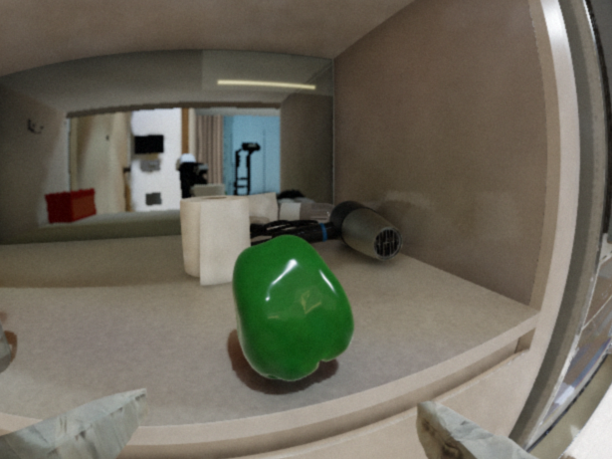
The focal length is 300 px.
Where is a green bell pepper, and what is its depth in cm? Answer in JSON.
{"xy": [283, 341], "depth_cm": 14.6}
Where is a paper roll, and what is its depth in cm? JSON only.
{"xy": [205, 220], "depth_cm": 34.5}
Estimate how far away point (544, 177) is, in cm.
23.2
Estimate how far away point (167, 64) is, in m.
0.551
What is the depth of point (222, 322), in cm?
25.5
